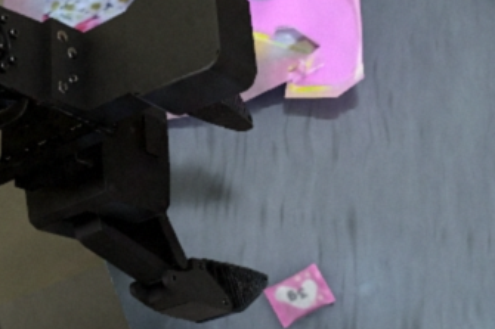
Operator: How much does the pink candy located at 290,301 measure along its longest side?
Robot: around 3.9cm
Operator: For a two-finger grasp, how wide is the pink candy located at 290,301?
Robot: around 2.6cm
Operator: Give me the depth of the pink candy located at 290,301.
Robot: around 68.1cm
